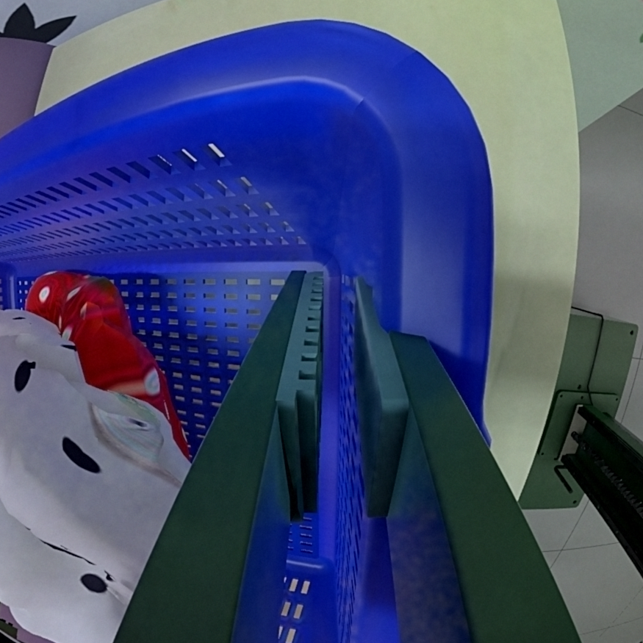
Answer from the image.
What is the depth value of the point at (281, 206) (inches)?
It's 4 inches away.
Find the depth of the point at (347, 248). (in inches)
The camera is 4 inches from the point at (347, 248).
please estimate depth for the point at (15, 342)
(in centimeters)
About 9 centimeters from the camera.
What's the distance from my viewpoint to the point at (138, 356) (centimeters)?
Around 13 centimeters.
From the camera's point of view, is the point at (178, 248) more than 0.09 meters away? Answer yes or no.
yes
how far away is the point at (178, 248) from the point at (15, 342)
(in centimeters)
Around 9 centimeters.
